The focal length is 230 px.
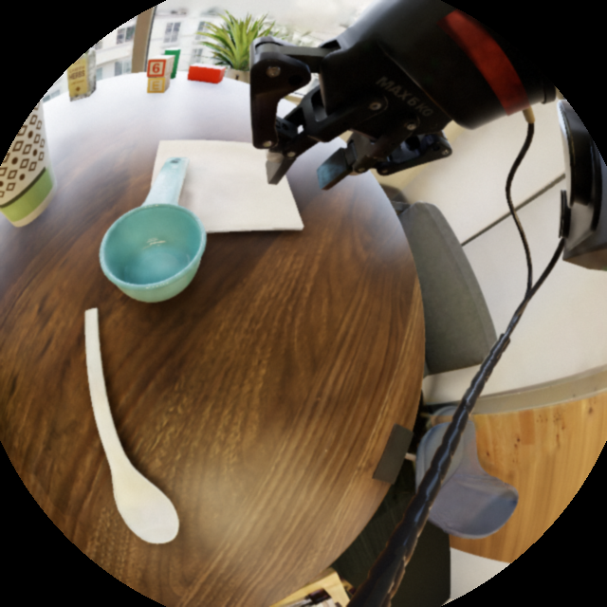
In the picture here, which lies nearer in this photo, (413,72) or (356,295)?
(413,72)

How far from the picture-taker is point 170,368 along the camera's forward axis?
0.113 metres

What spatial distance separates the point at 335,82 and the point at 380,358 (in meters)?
0.182

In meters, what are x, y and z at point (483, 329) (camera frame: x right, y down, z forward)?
(0.879, 0.128, 0.877)

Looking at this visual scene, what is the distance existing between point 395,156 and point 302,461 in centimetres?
22.1

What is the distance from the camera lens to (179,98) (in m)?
0.197

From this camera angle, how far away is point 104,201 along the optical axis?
0.121 m

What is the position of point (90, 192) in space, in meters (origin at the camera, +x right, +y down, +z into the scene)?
(-0.179, -0.094, 0.117)

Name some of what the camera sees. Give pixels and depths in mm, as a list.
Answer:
- blue scoop [156,237]: 127 mm
- red block [208,76]: 224 mm
- off-white spoon [151,514]: 70 mm
- potted green plant [233,56]: 384 mm

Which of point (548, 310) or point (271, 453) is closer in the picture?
point (271, 453)

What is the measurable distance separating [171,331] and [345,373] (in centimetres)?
12.0

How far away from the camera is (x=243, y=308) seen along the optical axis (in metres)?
0.144

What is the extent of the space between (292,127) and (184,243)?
0.100 metres

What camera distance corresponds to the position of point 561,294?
1.958 feet

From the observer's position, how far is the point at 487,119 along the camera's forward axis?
47 millimetres

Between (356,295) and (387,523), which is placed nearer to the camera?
(356,295)

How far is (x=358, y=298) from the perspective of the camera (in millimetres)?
186

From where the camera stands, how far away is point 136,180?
13.8 cm
